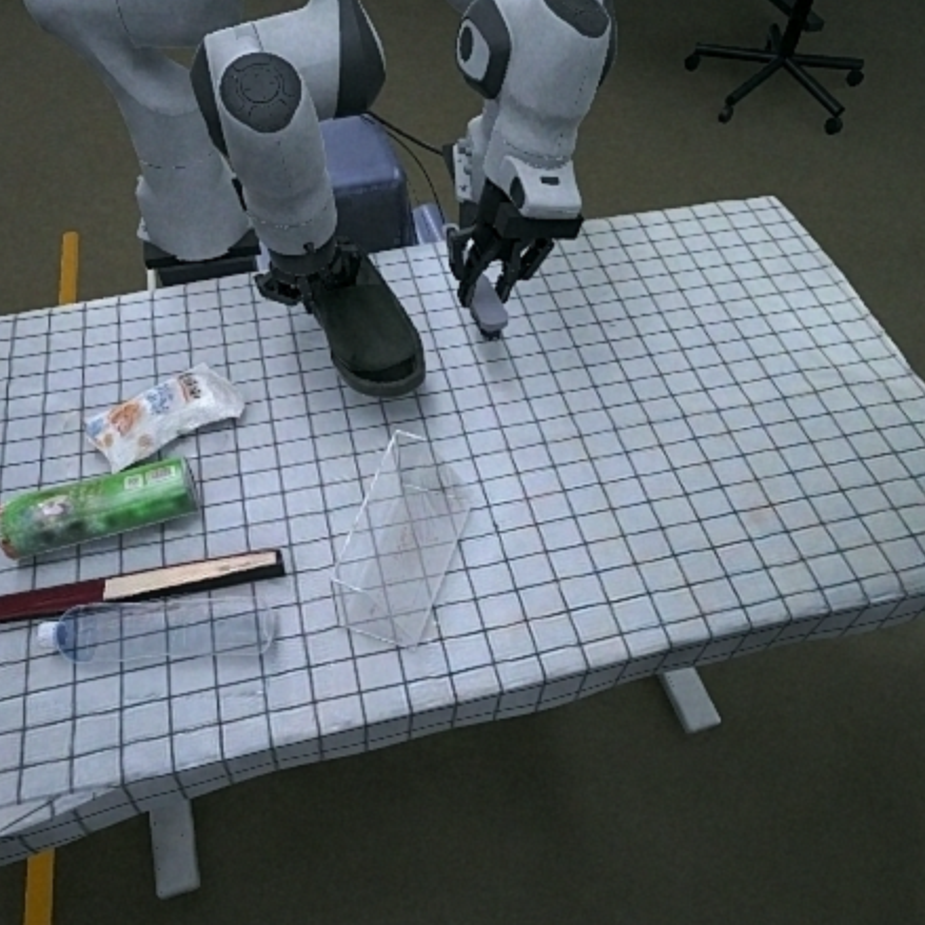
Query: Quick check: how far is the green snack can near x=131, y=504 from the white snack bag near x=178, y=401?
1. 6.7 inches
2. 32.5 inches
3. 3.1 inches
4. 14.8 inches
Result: 1. 6.7 inches
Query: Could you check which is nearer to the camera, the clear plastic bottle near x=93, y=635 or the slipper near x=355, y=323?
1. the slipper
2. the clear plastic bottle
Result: 2. the clear plastic bottle
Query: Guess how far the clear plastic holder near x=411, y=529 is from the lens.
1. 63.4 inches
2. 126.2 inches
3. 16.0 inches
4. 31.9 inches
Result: 4. 31.9 inches
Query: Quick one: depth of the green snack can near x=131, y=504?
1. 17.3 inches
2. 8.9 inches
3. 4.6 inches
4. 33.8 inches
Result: 4. 33.8 inches
